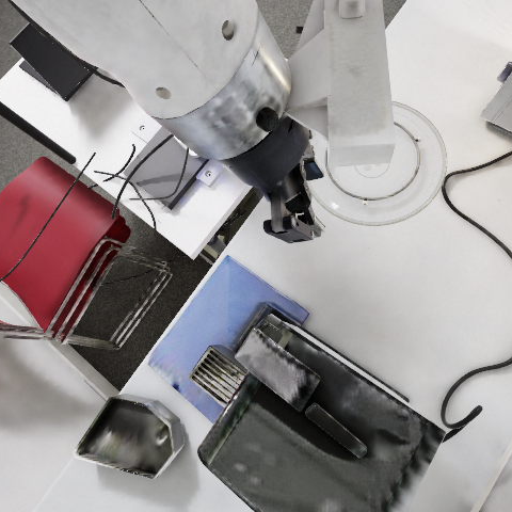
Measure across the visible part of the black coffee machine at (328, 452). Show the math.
True size ~ 32.6 cm
Opposite edges: (196, 363), (408, 506)
Size in the image = sqrt((408 - 196)**2 + (506 - 363)**2) = 256 px
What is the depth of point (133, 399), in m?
0.569
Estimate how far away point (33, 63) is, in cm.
81.5
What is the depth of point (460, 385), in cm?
53.1
